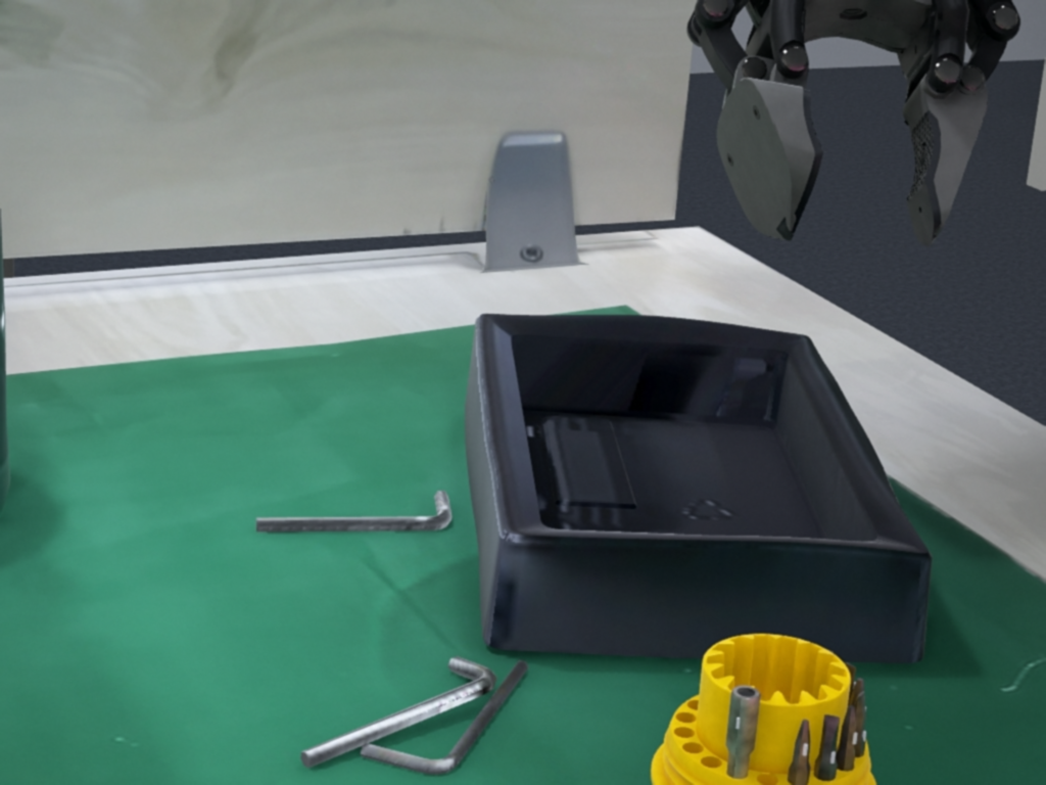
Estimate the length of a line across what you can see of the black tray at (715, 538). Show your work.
True size ≈ 12.5 cm
Edges: (469, 482), (893, 491)
Size in pixels = sqrt((893 - 469)^2 + (491 - 482)^2) = 424 px
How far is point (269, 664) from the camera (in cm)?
52.7
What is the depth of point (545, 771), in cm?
48.6
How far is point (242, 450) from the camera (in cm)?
66.0
